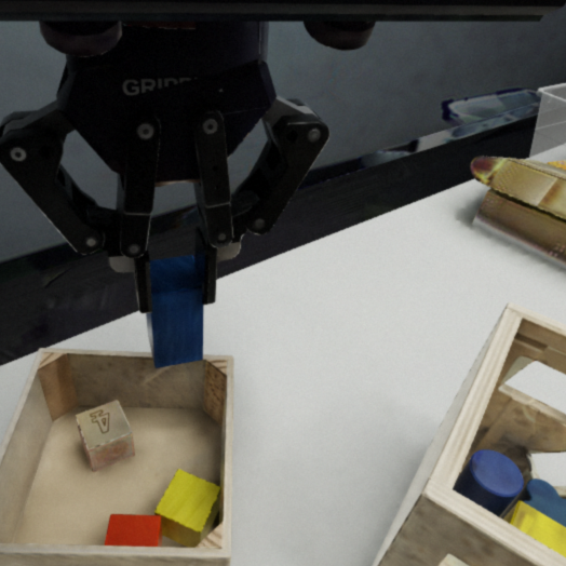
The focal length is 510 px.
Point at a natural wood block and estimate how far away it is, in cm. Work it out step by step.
Position in the image: (110, 436)
Endpoints: (96, 407), (116, 463)
Span in pixels = sqrt((116 - 96)^2 + (463 - 407)^2) = 59 px
Real span ≈ 3.9 cm
Depth = focal length * real span / span in pixels = 510 * 3.9 / 59 = 33.7 cm
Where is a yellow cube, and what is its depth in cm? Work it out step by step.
Position in the image: (182, 506)
Endpoints: (173, 539), (201, 478)
Span in pixels = sqrt((201 - 173)^2 + (539 - 478)^2) = 67 px
Real span ≈ 3.8 cm
Depth = focal length * real span / span in pixels = 510 * 3.8 / 67 = 28.9 cm
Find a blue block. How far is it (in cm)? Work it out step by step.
Position in the image: (174, 320)
Endpoints: (169, 258), (180, 363)
Span in pixels = sqrt((180 - 169)^2 + (363 - 258)^2) = 106 px
Real span ≈ 6.2 cm
Depth = focal length * real span / span in pixels = 510 * 6.2 / 106 = 29.8 cm
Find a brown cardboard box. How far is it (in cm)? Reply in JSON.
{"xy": [544, 204], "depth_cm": 52.0}
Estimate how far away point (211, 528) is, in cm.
31.3
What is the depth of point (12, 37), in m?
1.22
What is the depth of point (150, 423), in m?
0.37
